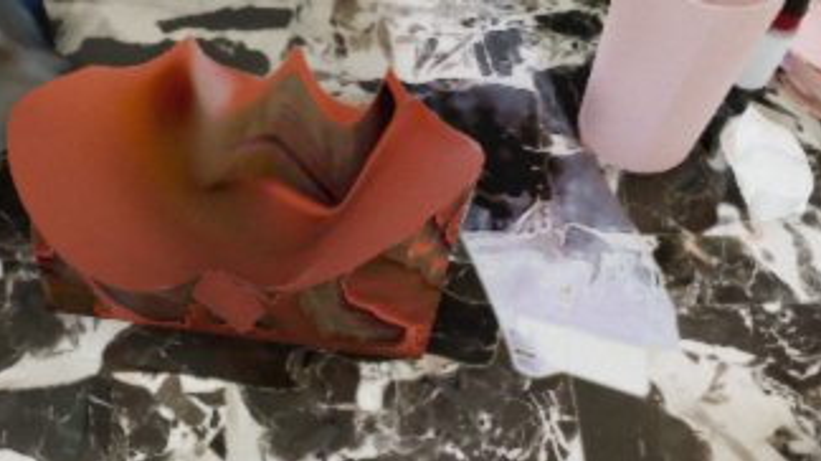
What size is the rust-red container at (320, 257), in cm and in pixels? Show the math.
True span: about 21.9 cm
Edge pixels: (8, 157), (465, 217)
Span in the image = sqrt((465 - 8)^2 + (217 - 157)^2) = 461 px
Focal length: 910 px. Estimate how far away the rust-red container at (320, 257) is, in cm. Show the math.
Distance = focal length * true span / span in the image = 910 * 21.9 / 461 = 43.2 cm
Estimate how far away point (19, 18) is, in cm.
52.2
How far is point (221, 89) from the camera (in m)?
0.489
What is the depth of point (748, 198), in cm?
51.8
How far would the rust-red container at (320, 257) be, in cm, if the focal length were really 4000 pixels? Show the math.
Distance = focal length * true span / span in the image = 4000 * 21.9 / 461 = 190.0 cm
